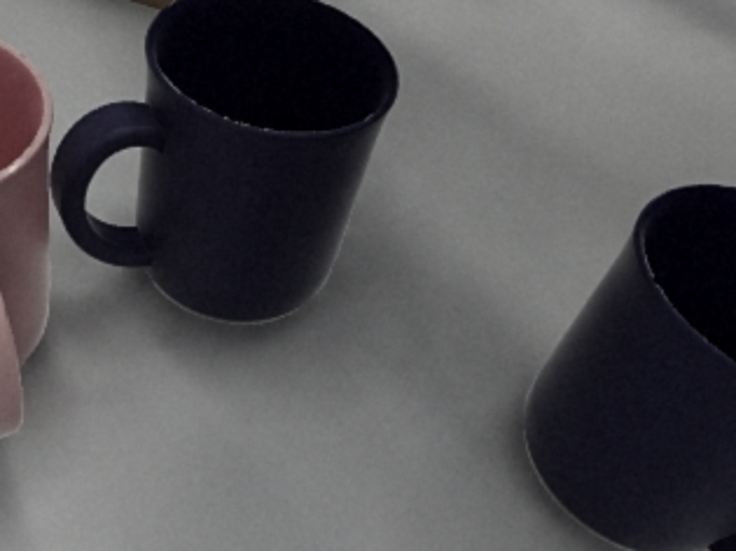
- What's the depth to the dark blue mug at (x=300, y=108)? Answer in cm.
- 32.0 centimeters.
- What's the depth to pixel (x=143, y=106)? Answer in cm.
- 25.7 centimeters.
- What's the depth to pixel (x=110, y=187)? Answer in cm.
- 34.1 centimeters.
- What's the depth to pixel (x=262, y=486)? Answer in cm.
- 27.1 centimeters.
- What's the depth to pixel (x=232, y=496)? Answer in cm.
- 26.6 centimeters.
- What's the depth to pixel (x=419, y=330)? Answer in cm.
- 33.3 centimeters.
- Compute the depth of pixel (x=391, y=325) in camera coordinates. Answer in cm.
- 33.1 centimeters.
